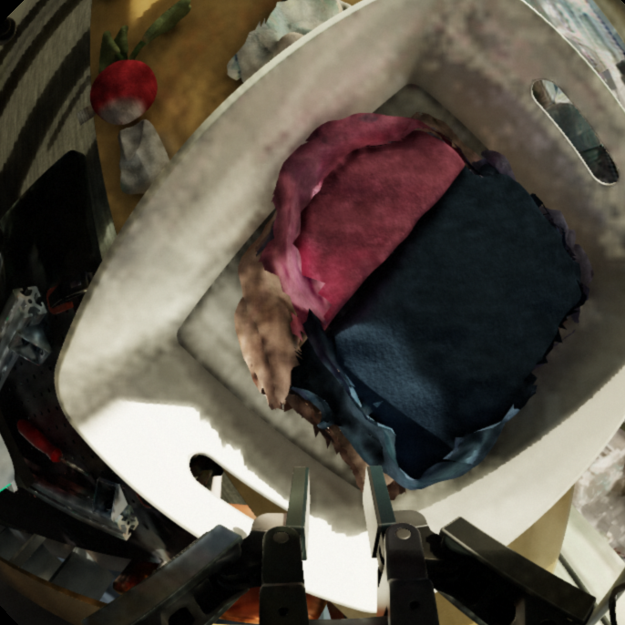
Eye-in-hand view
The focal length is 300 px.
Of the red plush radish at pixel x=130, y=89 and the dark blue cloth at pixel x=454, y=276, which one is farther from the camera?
the red plush radish
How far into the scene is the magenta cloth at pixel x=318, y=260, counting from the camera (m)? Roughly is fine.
~0.17 m
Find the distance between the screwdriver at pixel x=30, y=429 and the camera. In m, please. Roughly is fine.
~0.27 m
